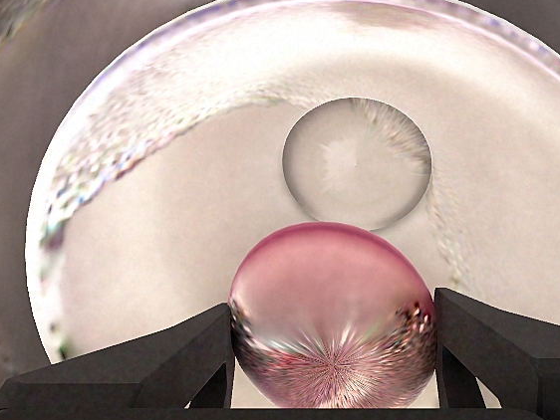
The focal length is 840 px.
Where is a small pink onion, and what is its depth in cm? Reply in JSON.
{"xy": [344, 300], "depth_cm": 16.3}
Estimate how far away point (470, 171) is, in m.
0.219
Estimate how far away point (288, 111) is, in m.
0.222
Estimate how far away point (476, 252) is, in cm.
22.1
